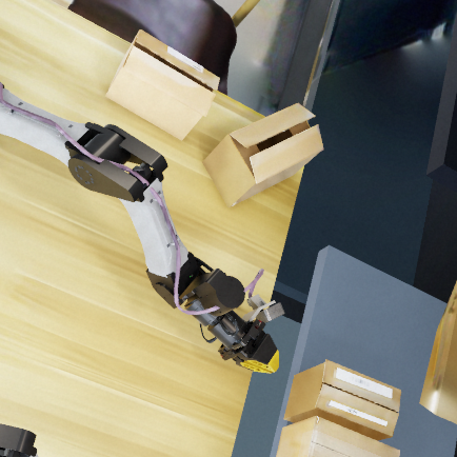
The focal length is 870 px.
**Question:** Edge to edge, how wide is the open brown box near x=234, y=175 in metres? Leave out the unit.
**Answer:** 0.24

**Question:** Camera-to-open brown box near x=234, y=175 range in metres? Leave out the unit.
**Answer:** 1.72

